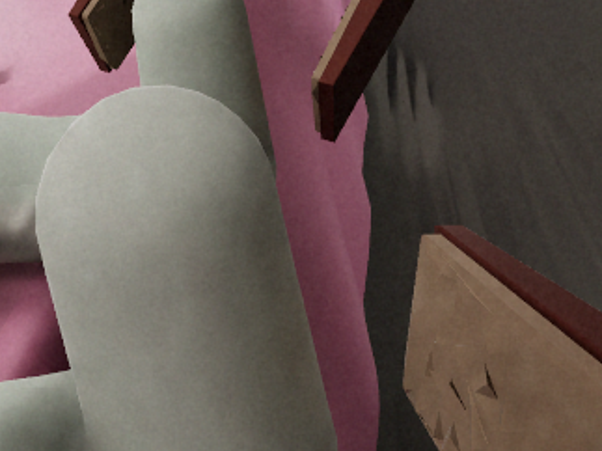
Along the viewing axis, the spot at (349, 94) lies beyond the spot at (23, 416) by 6 cm.
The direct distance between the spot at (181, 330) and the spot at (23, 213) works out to 10 cm.
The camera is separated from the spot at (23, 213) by 14 cm.
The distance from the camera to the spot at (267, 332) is 6 cm.
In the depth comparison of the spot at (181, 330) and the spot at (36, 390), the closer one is the spot at (181, 330).
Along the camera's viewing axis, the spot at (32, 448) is 7 cm out.
